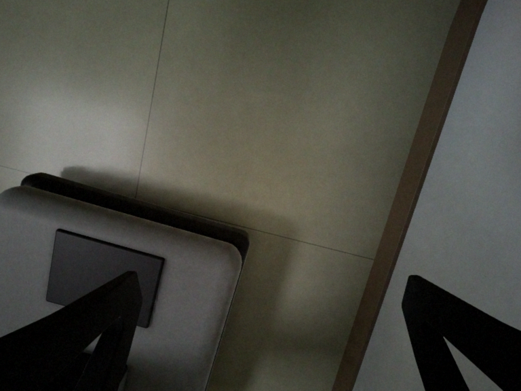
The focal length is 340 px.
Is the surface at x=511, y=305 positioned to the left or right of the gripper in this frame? right
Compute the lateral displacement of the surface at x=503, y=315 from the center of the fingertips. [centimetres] right: 27.9cm
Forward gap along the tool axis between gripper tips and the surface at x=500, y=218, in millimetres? 294mm
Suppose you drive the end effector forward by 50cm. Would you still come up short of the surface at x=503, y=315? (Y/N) N
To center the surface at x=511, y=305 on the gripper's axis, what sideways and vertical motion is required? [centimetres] right: 28.3cm and down: 21.3cm
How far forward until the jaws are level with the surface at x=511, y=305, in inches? 8.2in
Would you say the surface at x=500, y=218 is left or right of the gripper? right
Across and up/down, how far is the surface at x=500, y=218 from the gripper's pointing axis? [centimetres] right: 30.2cm and down: 14.8cm
